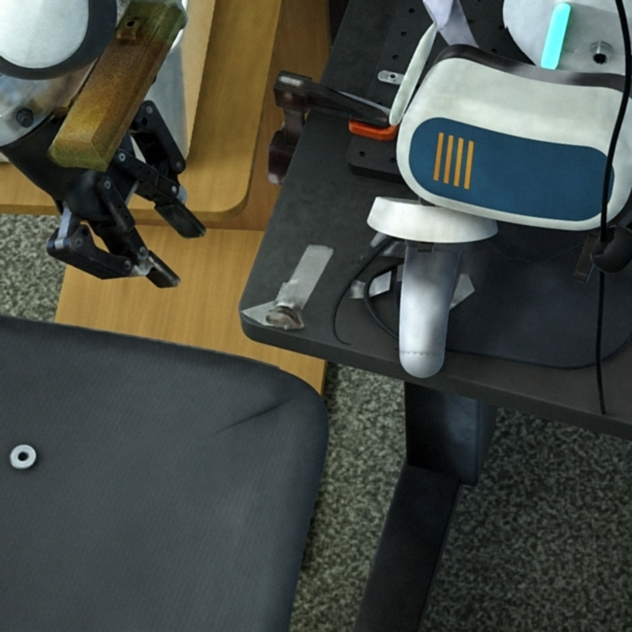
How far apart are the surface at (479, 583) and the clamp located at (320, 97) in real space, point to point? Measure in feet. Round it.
3 feet
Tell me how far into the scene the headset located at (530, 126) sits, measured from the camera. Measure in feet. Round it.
5 feet
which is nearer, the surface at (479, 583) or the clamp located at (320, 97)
the clamp located at (320, 97)
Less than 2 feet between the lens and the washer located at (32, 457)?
no
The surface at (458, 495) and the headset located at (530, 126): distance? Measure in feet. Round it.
3 feet
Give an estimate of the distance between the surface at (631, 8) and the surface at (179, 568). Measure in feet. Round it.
2 feet
